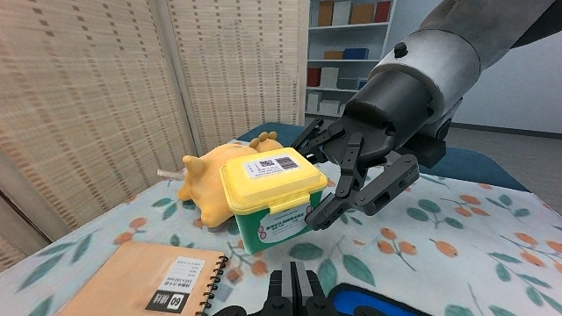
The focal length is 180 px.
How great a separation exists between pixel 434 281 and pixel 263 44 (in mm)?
729

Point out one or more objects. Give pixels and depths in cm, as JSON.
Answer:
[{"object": "box", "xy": [265, 213], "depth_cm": 14.3}]

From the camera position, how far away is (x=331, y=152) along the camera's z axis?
19.7 centimetres

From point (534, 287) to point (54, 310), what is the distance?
53.6 centimetres

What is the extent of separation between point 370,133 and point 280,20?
61.4cm

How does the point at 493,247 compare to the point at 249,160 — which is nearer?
the point at 249,160

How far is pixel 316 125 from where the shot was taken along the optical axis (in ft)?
0.781

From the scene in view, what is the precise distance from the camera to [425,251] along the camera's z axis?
248 mm

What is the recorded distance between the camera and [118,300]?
19.0 centimetres

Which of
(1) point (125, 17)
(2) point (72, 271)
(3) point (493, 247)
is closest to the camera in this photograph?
(2) point (72, 271)

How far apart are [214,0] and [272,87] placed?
312mm

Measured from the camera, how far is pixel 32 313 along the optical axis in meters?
0.186

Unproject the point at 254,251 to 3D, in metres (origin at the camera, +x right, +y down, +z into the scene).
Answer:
(-0.025, 0.086, 0.163)

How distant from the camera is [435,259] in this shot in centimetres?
23.8

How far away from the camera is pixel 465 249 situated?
0.250 metres

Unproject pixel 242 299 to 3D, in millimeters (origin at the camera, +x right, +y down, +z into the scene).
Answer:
(-42, 157, 198)

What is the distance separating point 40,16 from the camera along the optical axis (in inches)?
12.84

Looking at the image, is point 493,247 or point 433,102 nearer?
point 433,102
